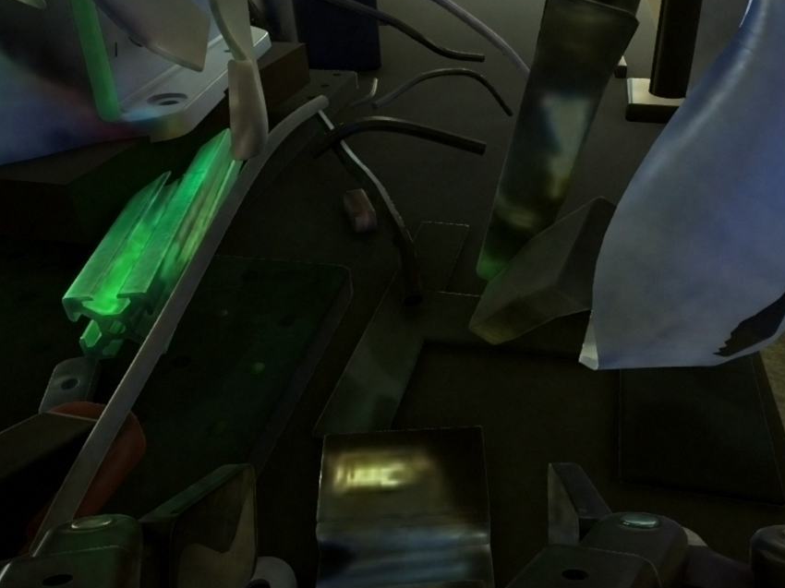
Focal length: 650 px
Do you need to move left to be aligned with pixel (668, 76)? Return JSON.
Answer: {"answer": false}
How much more forward travel do the fingers need to be level with pixel (668, 76) (centimeters)? Roughly is fine. Return JSON.
Answer: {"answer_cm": 28}
